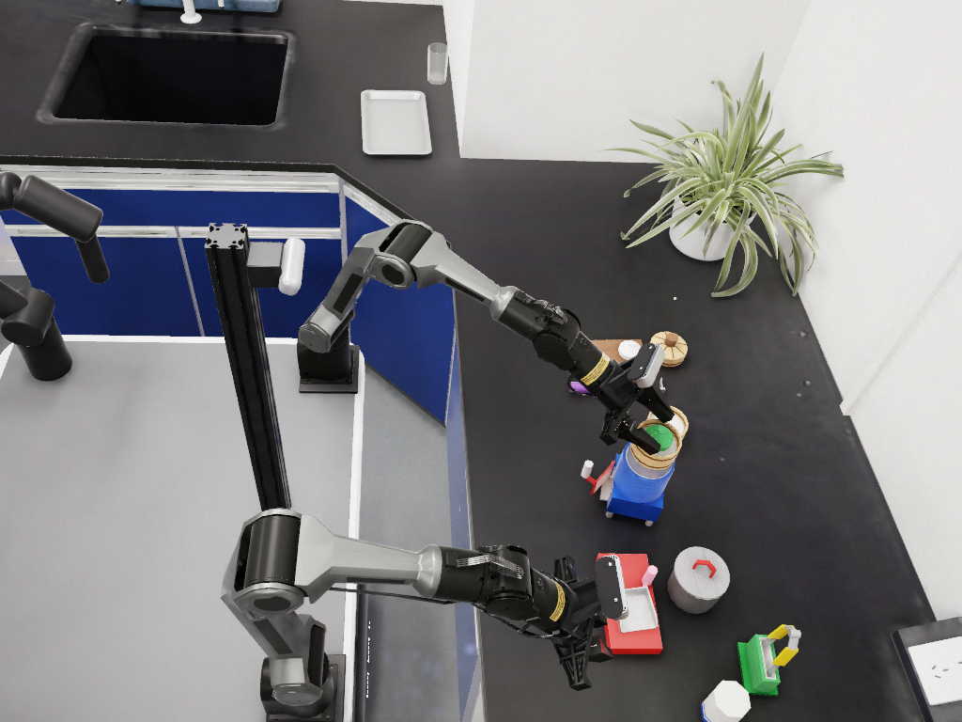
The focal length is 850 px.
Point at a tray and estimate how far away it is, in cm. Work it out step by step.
Location: (383, 122)
Endpoints: (361, 122), (428, 122)
Span in pixels = 428 - 361 = 67 px
Actual span ≈ 16.1 cm
Depth = focal length × actual span / span in pixels = 850 × 16.1 / 67 = 204.3 cm
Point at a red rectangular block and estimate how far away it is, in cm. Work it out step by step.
Location: (646, 637)
Endpoints: (606, 635), (660, 635)
Span in pixels = 660 - 606 = 54 px
Actual span ≈ 8.3 cm
Depth = focal length × actual span / span in pixels = 850 × 8.3 / 54 = 130.6 cm
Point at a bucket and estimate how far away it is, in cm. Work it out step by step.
Location: (679, 593)
Endpoints: (668, 584), (712, 606)
Span in pixels = √((712 - 668)² + (606 - 584)²) = 49 px
Actual span ≈ 7.4 cm
Depth = focal length × actual span / span in pixels = 850 × 7.4 / 49 = 128.4 cm
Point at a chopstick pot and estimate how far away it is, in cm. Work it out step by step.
Location: (721, 702)
Endpoints: (703, 701), (749, 701)
Span in pixels = 749 - 703 = 46 px
Actual span ≈ 6.6 cm
Depth = focal length × actual span / span in pixels = 850 × 6.6 / 46 = 122.0 cm
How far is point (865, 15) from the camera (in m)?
1.582
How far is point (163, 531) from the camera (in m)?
1.346
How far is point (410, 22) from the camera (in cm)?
240.2
